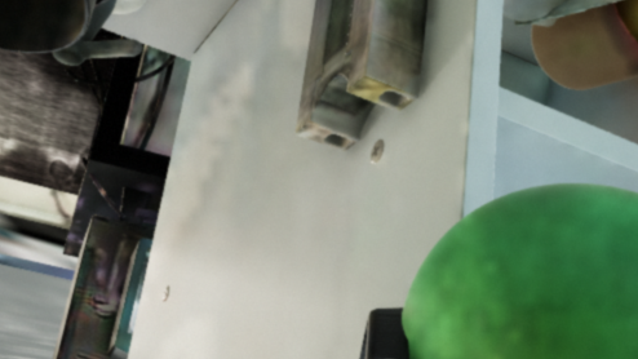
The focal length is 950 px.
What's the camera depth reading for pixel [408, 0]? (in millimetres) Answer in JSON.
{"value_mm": 274}
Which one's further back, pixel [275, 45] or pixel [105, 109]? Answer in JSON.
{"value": "pixel [105, 109]"}
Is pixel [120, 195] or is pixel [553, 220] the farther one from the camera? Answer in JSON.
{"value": "pixel [120, 195]"}
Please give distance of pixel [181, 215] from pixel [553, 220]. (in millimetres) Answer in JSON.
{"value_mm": 336}
